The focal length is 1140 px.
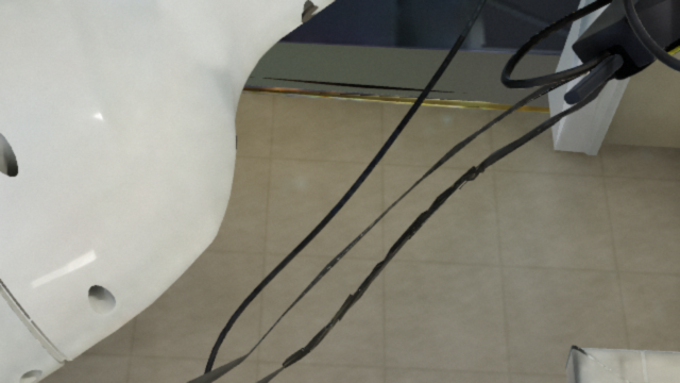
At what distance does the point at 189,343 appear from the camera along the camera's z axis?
205.5cm

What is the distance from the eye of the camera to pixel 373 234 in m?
2.219

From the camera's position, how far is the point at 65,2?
33.0 cm

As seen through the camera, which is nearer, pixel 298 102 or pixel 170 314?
pixel 170 314

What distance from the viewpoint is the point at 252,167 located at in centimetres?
229.0

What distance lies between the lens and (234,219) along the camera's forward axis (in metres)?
2.215

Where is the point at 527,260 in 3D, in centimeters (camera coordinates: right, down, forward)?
(36.5, 13.3, 221.2)

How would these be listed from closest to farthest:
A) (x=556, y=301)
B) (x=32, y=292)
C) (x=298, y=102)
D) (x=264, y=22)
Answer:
(x=32, y=292) < (x=264, y=22) < (x=556, y=301) < (x=298, y=102)

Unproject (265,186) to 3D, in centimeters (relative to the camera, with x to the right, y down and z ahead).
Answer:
(-14.9, -1.0, 226.6)

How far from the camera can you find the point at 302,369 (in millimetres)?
2042

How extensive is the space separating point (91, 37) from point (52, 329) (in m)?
0.084

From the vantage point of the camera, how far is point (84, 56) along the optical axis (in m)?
0.319

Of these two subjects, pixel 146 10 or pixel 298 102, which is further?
pixel 298 102

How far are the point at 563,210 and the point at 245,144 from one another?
2.156 ft

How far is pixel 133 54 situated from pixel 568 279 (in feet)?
6.373

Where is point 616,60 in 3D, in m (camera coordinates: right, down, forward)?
(0.119, -0.057, 0.490)

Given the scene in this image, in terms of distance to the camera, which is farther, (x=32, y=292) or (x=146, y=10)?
(x=146, y=10)

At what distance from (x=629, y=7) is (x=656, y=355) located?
65.3 centimetres

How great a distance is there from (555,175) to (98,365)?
98.9 cm

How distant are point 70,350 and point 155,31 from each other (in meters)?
0.099

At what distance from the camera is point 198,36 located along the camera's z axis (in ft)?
1.228

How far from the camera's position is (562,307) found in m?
2.155

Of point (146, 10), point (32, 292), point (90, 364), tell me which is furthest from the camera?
point (90, 364)
